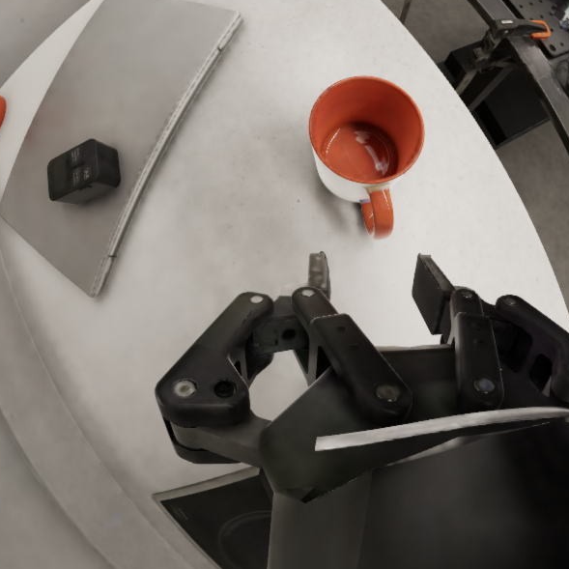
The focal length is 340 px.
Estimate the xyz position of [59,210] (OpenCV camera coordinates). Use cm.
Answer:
(-27.0, -8.2, 33.9)

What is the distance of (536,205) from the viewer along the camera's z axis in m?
1.041

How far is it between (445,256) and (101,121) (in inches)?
15.77

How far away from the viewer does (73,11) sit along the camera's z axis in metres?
0.373

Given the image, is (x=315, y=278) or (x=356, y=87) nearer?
(x=315, y=278)

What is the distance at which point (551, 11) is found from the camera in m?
0.266

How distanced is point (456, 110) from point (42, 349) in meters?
0.593

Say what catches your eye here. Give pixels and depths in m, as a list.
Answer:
- black block (101, 171): 0.288 m
- silver laptop (156, 42): 0.301 m
- white mug (383, 118): 0.265 m

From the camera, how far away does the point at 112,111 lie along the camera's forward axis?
316 mm

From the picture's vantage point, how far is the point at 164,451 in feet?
1.226

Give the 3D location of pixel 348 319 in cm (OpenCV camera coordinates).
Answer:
(1.9, 1.0, 10.0)

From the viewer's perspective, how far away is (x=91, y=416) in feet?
1.270

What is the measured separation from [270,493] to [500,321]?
0.332 feet

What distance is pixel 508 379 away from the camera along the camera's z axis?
0.263 feet

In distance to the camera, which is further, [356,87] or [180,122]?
[180,122]

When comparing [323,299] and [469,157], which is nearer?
[323,299]

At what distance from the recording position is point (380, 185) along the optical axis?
22.1 cm

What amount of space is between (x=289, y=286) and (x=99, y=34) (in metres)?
0.440
